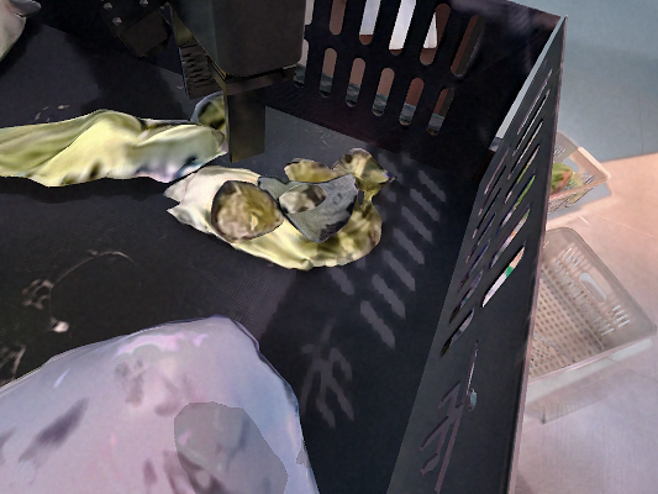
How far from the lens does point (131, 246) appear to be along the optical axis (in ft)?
1.029

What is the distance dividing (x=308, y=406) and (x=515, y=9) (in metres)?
0.294

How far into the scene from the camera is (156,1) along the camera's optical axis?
8.55 inches

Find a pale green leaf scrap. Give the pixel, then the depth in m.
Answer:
(311, 198), 0.326 m

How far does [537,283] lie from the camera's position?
151 millimetres

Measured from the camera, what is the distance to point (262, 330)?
29.0cm

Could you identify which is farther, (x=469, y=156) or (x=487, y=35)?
(x=469, y=156)

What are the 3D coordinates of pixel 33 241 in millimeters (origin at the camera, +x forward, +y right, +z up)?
(304, -204, 4)

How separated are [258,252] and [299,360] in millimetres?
79

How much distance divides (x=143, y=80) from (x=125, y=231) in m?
0.189

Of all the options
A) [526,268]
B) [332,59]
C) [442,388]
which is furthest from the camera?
[332,59]

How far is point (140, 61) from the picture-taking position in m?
0.449

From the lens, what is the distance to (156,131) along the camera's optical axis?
0.930ft

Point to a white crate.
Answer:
(588, 258)

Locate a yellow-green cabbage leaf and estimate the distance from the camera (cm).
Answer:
(140,142), 27.7 cm

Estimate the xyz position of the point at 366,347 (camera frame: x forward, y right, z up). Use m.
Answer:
(0.294, 0.024, -0.066)

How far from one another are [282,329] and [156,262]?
101 mm

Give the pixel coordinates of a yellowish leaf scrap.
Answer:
[243,213]

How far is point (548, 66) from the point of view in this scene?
28.8cm

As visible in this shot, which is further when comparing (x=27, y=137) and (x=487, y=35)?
(x=487, y=35)

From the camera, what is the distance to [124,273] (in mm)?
300
